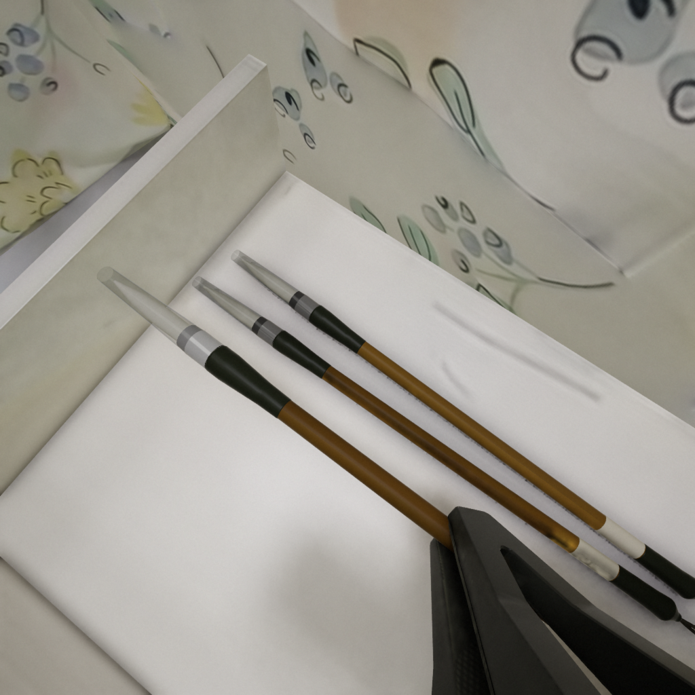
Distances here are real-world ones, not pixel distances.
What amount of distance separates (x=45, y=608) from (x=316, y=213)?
0.221 metres

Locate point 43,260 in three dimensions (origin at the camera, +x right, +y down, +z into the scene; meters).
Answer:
(-0.108, -0.031, 0.149)

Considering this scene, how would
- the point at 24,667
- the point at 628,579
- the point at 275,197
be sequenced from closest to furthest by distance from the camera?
the point at 24,667
the point at 628,579
the point at 275,197

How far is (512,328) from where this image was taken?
8.55 inches

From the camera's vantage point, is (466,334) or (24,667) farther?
(466,334)

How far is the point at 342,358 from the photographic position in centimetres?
21.1

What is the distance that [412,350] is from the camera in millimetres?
213

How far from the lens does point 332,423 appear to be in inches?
7.96

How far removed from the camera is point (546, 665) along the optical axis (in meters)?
0.073

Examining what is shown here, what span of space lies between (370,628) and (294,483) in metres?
0.068

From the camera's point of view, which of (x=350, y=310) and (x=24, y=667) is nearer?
(x=24, y=667)

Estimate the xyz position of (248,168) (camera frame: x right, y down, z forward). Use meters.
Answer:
(-0.049, -0.089, 0.209)

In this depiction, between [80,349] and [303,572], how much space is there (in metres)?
0.137

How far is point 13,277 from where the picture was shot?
56.8 cm

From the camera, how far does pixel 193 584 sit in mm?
182

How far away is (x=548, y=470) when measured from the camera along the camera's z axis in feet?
0.650

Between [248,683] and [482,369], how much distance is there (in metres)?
0.171
